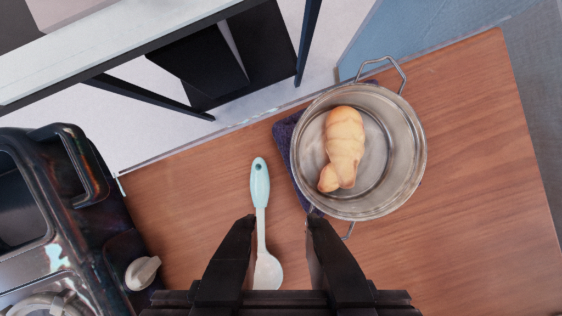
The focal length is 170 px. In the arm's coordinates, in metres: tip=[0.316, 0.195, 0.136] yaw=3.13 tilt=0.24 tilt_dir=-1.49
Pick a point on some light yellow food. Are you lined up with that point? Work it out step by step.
Light yellow food: pixel (339, 129)
Spot straight below the gripper: (282, 196)
Offset right in the image ≈ 0.045 m
Offset up in the image ≈ 0.065 m
Image right, in the arm's axes = (cos(yaw), sin(yaw)) = (cos(3.13), sin(3.13)) = (-1.000, 0.012)
Image up, in the arm's axes = (-sin(yaw), cos(yaw)) = (-0.012, -1.000)
Move = offset right · image right + offset up · image up = 0.045 · (-1.000, 0.012) + 0.065 · (-0.012, -1.000) = (-0.046, -0.064) m
Goal = tip + move = (0.316, 0.195) + (-0.046, -0.064) = (0.270, 0.131) m
Length of the move = √((-0.046)² + (-0.064)²) = 0.079 m
Lined up (within 0.02 m)? 0.079 ≥ 0.02, so no
